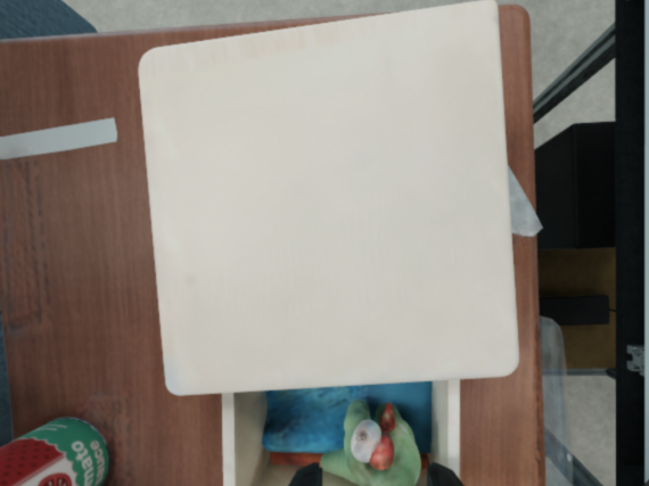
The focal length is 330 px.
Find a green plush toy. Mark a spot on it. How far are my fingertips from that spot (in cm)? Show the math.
Where the fingertips would meet: at (374, 484), depth ≈ 14.8 cm
Green plush toy: at (388, 441), depth ≈ 15.7 cm
Forward = object depth − fingertip depth = 15.7 − 14.8 = 0.9 cm
Right of the fingertips ≈ 0.7 cm
Down from the fingertips ≈ -1.5 cm
Straight-line distance = √(forward² + right² + down²) = √(0.9² + 0.7² + (-1.5)²) = 1.9 cm
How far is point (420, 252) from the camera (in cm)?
13.6
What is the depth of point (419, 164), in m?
0.135
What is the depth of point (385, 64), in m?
0.134
